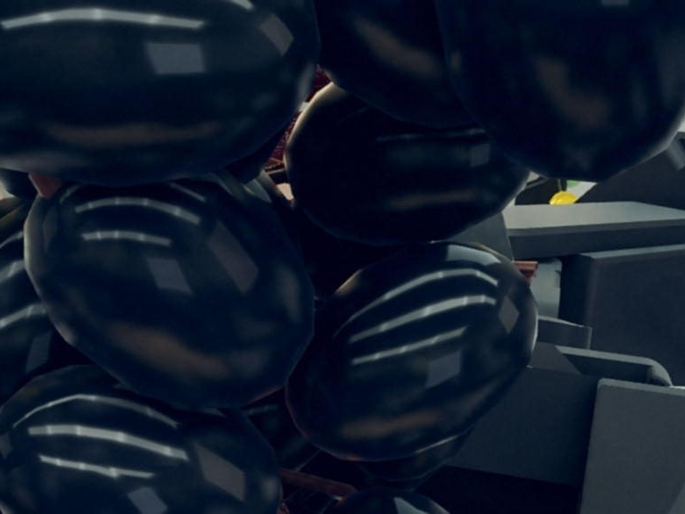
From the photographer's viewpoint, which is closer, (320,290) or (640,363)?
(320,290)

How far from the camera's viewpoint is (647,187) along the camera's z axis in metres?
0.45

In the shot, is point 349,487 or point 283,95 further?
point 349,487

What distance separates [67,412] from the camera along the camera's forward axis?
8.4 cm

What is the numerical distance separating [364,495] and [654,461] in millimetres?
73

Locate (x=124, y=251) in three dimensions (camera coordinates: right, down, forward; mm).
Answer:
(-15, 0, 73)

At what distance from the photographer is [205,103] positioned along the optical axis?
62mm

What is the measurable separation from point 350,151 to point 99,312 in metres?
0.03

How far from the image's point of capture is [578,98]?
0.07m

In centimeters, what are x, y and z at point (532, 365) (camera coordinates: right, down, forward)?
(3.6, 2.1, 20.4)

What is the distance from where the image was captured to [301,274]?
84 millimetres

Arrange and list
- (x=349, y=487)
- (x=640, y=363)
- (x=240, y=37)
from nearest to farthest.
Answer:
(x=240, y=37)
(x=349, y=487)
(x=640, y=363)

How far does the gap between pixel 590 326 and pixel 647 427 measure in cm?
18.9

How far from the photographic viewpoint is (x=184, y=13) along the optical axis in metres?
0.06

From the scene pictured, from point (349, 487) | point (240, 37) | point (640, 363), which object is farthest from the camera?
point (640, 363)

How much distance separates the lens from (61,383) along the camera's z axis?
86mm

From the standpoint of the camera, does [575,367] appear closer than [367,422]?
No

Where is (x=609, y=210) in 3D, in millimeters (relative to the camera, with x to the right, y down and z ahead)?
(102, -18, 409)

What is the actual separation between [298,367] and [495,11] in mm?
45

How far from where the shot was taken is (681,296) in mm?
396

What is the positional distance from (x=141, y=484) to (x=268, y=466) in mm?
12

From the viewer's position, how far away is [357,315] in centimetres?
9.6

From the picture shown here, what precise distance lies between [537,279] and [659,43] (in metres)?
0.25
